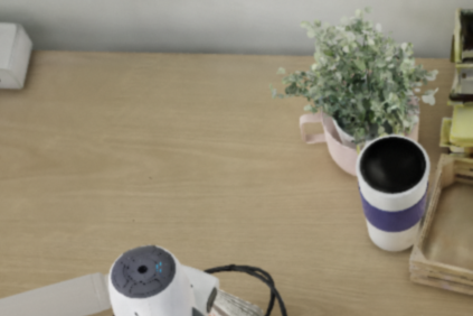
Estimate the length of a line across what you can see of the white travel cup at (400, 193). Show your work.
Physical size ≈ 8.1 cm
Opposite edges: (360, 193), (427, 193)
Apparent size = 427 - 360 = 67 px
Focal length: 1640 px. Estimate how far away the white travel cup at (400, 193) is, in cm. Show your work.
Distance from the camera = focal length · physical size / apparent size = 1640 · 8.1 / 67 = 198.3 cm
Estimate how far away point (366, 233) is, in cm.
214.3
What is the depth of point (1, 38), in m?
2.33
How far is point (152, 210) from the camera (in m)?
2.22
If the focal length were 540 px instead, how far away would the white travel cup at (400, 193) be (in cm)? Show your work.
Distance from the camera = focal length · physical size / apparent size = 540 · 8.1 / 67 = 65.3 cm
